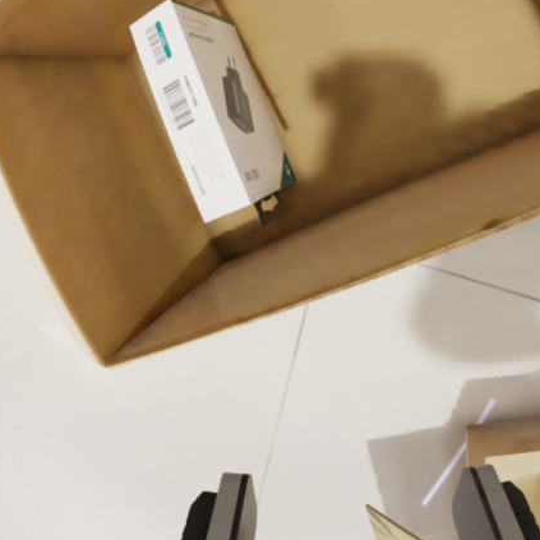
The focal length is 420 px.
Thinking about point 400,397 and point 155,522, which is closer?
point 400,397

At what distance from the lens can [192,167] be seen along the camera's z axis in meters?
0.263

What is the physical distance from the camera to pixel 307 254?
9.72 inches

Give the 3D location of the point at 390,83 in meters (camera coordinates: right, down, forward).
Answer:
(0.090, -0.143, 0.287)

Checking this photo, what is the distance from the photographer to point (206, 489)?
1.850ft

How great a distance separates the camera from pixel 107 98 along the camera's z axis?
1.055ft

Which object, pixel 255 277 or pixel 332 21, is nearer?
pixel 255 277

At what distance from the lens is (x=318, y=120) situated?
1.043 ft

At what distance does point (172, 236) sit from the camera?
1.122ft

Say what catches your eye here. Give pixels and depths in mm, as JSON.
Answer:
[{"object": "charger box", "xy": [212, 107], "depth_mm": 244}]

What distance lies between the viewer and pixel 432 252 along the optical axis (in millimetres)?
149

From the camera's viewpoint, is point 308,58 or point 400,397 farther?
point 400,397

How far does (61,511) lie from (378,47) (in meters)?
1.151

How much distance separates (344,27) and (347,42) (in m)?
0.013

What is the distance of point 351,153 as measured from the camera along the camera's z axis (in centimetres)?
31.8

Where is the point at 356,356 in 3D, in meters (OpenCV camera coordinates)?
(0.082, 0.085, 0.391)

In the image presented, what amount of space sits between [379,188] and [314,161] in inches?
2.27

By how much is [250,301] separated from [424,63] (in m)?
0.221
